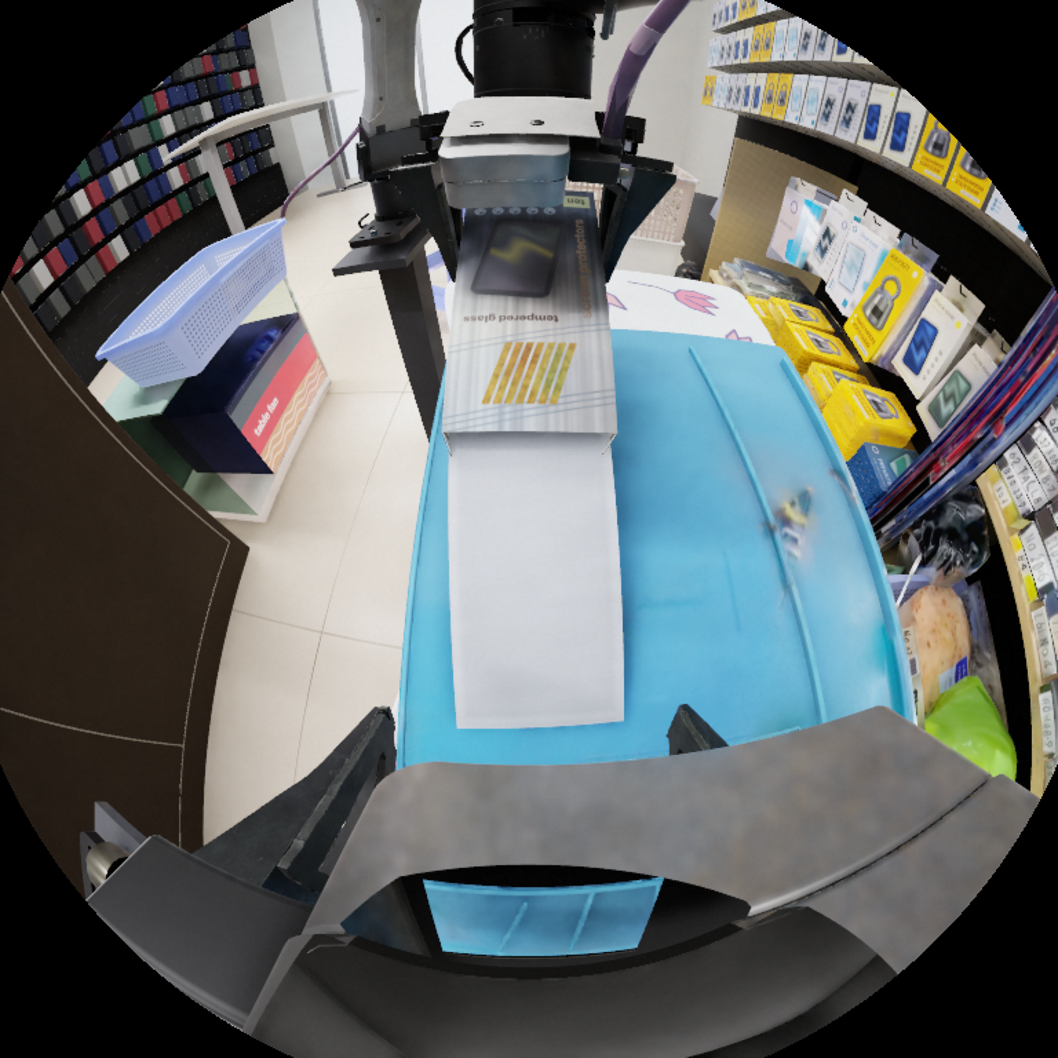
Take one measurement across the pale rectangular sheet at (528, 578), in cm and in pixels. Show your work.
True size ~ 7.7 cm
Endpoints: (449, 581), (619, 575)
Size in pixels = sqrt((619 - 449)**2 + (581 - 575)**2) = 170 px
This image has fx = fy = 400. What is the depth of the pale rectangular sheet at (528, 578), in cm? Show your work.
Distance from the camera = focal length * true size / size in pixels = 400 * 7.7 / 170 = 18.1 cm
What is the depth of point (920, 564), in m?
0.373
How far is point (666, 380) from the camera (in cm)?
27.5
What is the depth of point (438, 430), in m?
0.252
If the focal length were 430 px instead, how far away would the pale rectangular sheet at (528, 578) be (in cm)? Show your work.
Distance from the camera = focal length * true size / size in pixels = 430 * 7.7 / 170 = 19.5 cm
